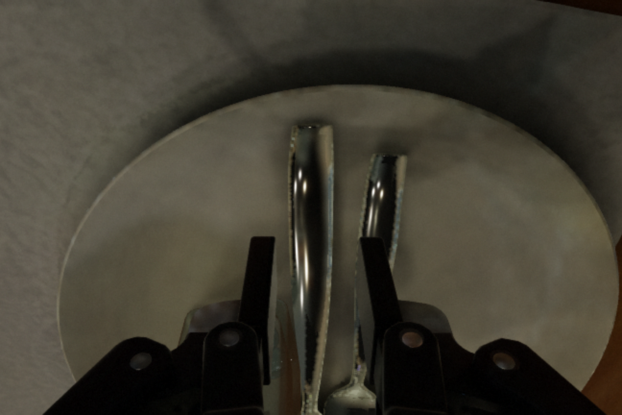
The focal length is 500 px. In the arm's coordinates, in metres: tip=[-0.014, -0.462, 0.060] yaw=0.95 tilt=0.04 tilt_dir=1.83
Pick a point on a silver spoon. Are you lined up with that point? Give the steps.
Silver spoon: at (305, 265)
Spot straight below the gripper: (311, 207)
Gap right in the image ≈ -0.002 m
Gap up in the image ≈ -0.023 m
Image right, in the arm's axes = (cos(yaw), sin(yaw)) = (cos(0.95), sin(0.95)) = (0.582, 0.813)
Image up, in the arm's axes = (-sin(yaw), cos(yaw)) = (-0.813, 0.582)
Move = gap right · image right + gap up · image up = -0.002 · (0.582, 0.813) + (-0.023) · (-0.813, 0.582) = (0.018, -0.015) m
New position = tip + move = (-0.014, -0.462) + (0.018, -0.015) = (0.004, -0.477) m
Length of the move = √(0.018² + (-0.015)²) = 0.023 m
Lined up (within 0.02 m)? 0.023 ≥ 0.02, so no
